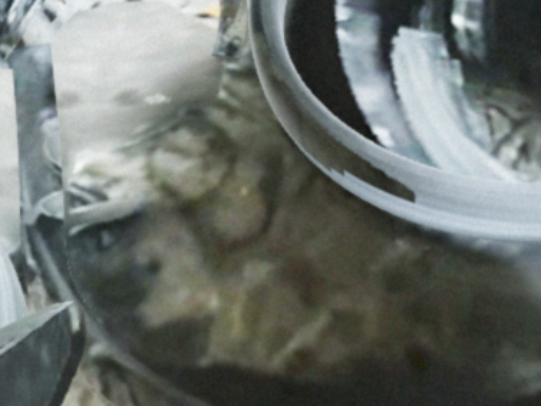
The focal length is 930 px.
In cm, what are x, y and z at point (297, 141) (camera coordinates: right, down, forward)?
(1.2, -2.7, 40.9)

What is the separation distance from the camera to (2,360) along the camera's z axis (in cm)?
10.4

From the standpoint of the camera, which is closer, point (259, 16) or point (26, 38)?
point (259, 16)

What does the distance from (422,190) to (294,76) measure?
0.262 ft

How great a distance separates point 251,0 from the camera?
1.428 feet

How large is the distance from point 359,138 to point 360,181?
1.8cm

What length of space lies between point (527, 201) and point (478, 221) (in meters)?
0.022

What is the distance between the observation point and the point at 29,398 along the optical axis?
4.37 inches

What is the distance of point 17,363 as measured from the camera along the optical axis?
0.108m

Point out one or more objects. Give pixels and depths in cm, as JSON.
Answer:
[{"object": "round black container", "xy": [349, 155], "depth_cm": 38.0}]

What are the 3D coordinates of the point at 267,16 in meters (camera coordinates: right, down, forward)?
(-0.001, -0.086, 0.426)

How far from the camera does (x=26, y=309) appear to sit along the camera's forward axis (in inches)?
15.19

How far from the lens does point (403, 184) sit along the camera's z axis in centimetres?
37.1

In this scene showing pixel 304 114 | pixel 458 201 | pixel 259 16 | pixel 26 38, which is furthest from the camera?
pixel 26 38

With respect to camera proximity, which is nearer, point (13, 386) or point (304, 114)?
point (13, 386)

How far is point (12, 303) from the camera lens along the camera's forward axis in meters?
0.367

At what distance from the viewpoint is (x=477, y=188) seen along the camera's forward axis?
0.361 m
